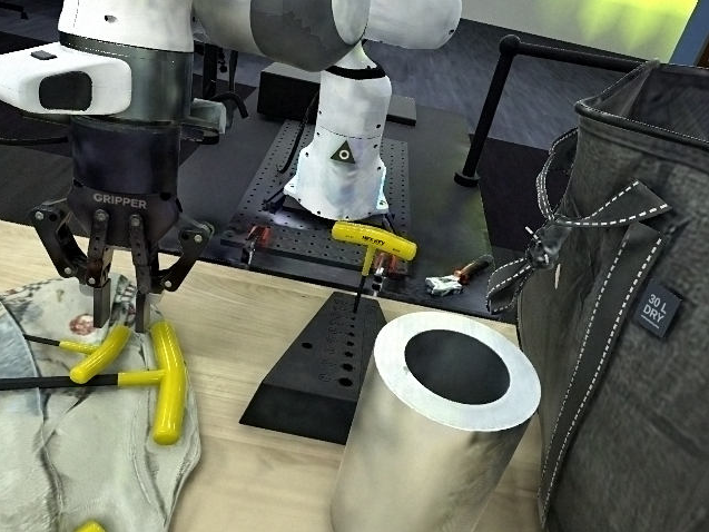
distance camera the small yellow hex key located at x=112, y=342 18.6 inches
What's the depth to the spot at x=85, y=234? 85.5 inches
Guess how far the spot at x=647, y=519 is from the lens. 12.1 inches
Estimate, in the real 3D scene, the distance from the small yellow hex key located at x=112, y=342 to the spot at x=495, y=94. 37.5 inches
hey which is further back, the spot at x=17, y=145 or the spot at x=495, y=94 The spot at x=495, y=94
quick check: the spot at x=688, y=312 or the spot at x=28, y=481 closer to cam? The spot at x=688, y=312
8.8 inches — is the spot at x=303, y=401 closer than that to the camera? No
